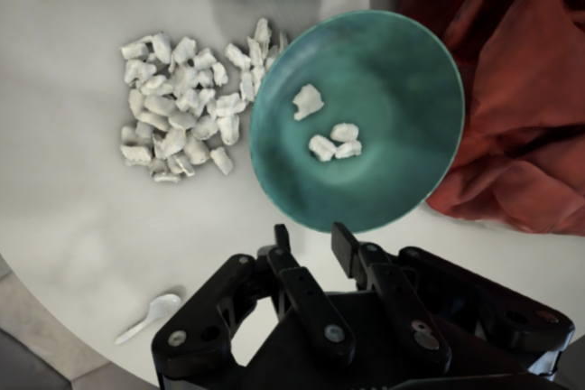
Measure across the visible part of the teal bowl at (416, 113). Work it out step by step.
True size ≈ 17.2 cm
Edge pixels: (284, 49), (429, 194)
Size in the image = √((429 - 284)² + (194 - 49)²) = 205 px
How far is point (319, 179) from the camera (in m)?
0.266
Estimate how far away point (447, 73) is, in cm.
18.2
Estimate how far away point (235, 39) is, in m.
0.224
